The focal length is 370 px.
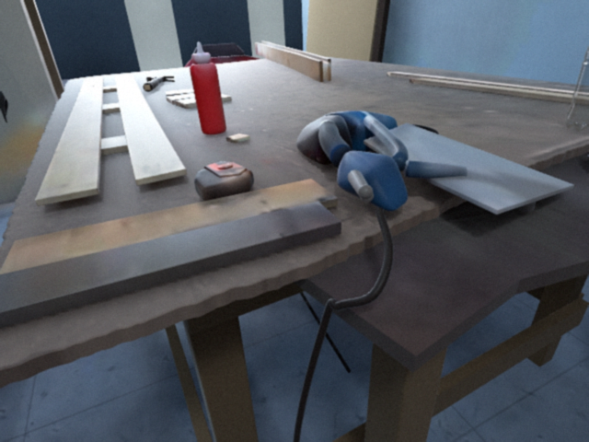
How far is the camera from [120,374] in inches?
50.94

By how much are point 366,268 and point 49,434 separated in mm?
1244

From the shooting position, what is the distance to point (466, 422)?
1.088 m

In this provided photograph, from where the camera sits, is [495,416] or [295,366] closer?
[495,416]

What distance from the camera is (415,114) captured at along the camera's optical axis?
0.900m

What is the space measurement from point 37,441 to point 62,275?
3.632ft

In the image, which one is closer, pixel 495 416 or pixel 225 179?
pixel 225 179

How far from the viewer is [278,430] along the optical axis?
3.582 feet

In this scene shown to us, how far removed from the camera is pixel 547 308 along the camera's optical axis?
1.159m

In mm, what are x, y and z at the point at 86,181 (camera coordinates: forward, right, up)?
(543, -310, 58)

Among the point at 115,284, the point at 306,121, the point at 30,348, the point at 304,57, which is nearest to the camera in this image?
the point at 30,348

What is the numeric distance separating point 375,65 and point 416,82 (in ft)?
1.672

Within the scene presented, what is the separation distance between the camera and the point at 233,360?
0.543 metres

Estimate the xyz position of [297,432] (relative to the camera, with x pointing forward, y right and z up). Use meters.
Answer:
(0.441, 0.004, -0.255)

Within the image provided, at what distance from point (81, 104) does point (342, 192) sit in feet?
3.130

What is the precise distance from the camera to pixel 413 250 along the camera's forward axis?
1.403ft

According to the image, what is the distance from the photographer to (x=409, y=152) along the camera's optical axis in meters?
0.551
